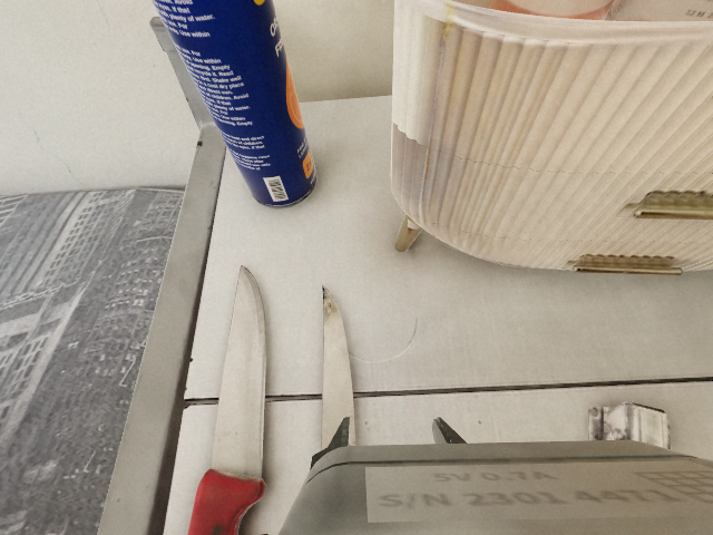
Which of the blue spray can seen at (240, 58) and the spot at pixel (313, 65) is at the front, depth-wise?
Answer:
The blue spray can seen at (240, 58)
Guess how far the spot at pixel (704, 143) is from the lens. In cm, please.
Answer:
12.7 centimetres
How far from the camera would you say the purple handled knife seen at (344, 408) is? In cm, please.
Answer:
22.3 centimetres
